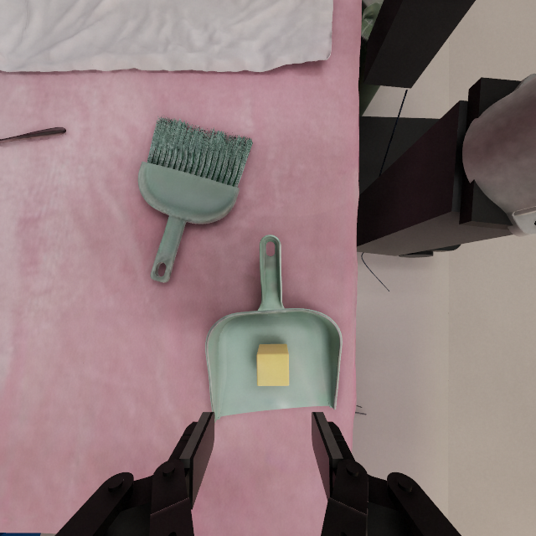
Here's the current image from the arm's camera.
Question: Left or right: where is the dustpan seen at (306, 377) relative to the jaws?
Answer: right

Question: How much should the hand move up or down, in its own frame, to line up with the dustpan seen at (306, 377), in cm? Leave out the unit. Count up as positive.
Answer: -1.8

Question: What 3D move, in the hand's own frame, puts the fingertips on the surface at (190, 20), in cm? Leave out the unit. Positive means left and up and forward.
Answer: [9.5, 42.2, 10.8]

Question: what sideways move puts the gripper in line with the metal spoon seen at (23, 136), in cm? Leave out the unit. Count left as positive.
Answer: 29.9

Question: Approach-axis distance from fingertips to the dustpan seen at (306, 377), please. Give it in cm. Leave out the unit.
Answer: 10.7

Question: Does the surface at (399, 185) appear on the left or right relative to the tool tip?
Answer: right

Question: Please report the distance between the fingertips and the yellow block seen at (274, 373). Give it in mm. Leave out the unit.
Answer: 74

